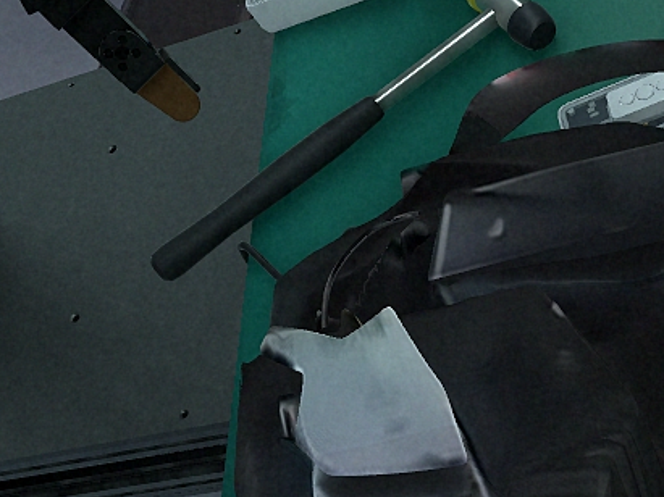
Compute the depth of pixel (440, 333) in camera coordinates. 412 mm
Estimate the distance from the camera to the black bag at (630, 323). 398 mm
Report the depth value at pixel (89, 462). 1023 mm
Given pixel (454, 158) and pixel (81, 320), return the one farther from the camera. pixel (81, 320)
how far between pixel (454, 158) and the black bag at (630, 323) 129 mm
Pixel (479, 158) vs pixel (89, 334), which is nearer the lens? pixel (479, 158)
the depth at pixel (432, 405)? 369 mm
